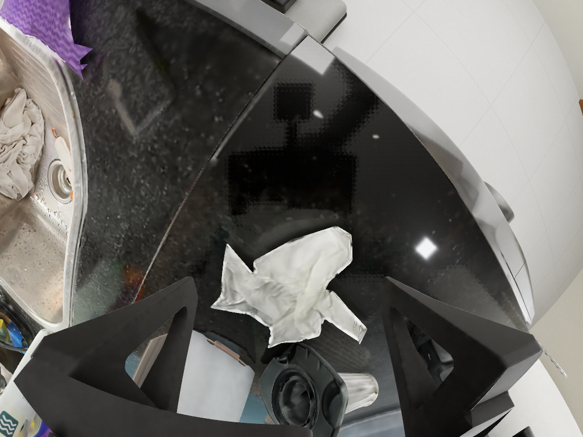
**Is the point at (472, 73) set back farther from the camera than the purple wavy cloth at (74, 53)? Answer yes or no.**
yes

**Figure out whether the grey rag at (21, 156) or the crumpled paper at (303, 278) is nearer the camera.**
the crumpled paper

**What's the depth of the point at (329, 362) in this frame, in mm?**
217 millimeters

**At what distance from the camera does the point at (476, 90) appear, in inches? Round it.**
36 inches

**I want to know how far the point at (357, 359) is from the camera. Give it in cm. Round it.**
22 centimeters

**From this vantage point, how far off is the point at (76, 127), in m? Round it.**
0.13 meters

